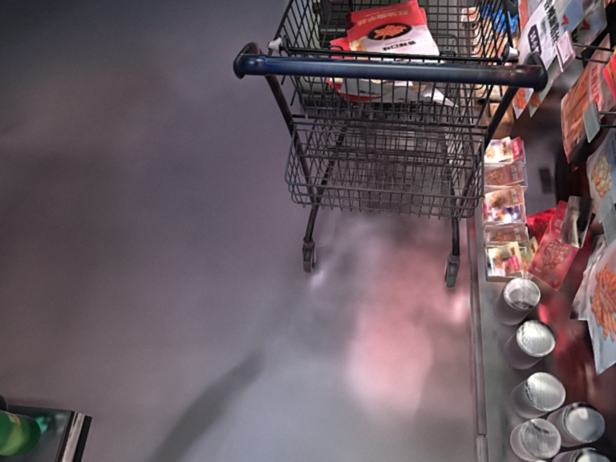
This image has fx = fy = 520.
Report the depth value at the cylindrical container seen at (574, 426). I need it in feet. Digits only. 3.9
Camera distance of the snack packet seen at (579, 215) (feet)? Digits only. 3.9
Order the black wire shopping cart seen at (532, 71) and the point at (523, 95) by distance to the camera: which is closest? black wire shopping cart seen at (532, 71)
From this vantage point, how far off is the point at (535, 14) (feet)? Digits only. 4.7
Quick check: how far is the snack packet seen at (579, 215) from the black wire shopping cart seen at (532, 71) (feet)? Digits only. 1.8
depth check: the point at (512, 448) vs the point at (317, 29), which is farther point at (317, 29)
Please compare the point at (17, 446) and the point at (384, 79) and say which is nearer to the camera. point at (384, 79)
